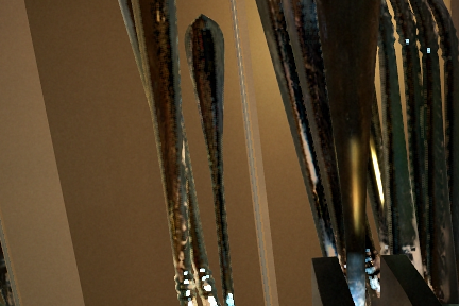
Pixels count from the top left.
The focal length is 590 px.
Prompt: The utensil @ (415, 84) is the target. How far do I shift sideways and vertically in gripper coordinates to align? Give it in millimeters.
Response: 18 millimeters right / 56 millimeters up

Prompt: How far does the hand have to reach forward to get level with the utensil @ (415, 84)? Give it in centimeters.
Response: 2.0 centimeters

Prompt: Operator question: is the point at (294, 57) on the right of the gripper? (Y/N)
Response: N

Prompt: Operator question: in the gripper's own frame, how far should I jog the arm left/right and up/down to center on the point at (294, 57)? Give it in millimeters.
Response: 18 millimeters left / 63 millimeters up

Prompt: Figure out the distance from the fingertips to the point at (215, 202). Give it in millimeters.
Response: 56 millimeters

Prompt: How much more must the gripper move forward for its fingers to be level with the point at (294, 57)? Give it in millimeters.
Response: 19 millimeters

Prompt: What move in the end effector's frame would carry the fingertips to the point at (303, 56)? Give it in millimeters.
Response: 16 millimeters left / 64 millimeters up / 17 millimeters forward

